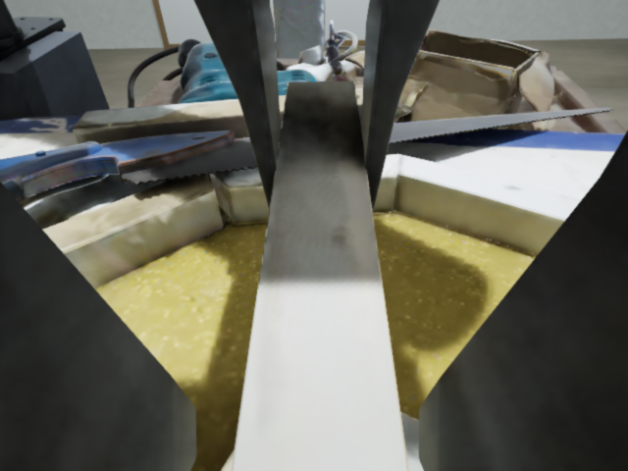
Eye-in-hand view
Operator: How far should the end effector advance along its axis to be level with the hand saw at pixel column 111, row 157?
Robot: approx. 0.154 m
Operator: Compare pixel column 130, row 280 and pixel column 85, row 208: which is nearer the fingertips?
Robot: pixel column 130, row 280
Operator: What's the distance from my viewpoint to pixel column 591, row 172?
Robot: approx. 0.280 m
Operator: Which way must you shift to be aligned with the hand saw at pixel column 111, row 157: left or right?
Robot: left
Operator: The gripper should point straight at pixel column 591, row 172. How far must it move in each in-plane direction?
Robot: right by 0.194 m and up by 0.078 m
